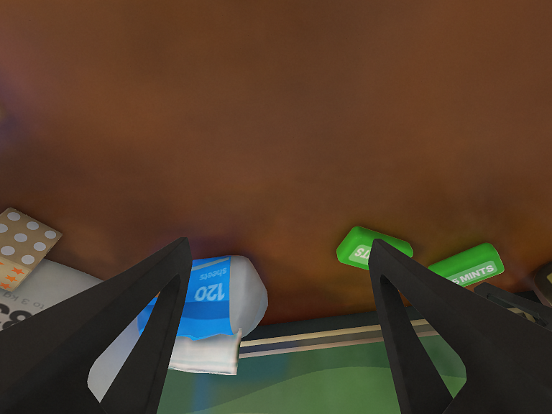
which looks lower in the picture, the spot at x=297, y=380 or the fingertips The spot at x=297, y=380.
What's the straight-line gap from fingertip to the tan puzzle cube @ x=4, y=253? 31.3 cm.
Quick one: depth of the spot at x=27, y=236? 29.6 cm.
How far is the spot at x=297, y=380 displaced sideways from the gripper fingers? Right by 1.4 cm.
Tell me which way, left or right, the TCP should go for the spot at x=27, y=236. Left.
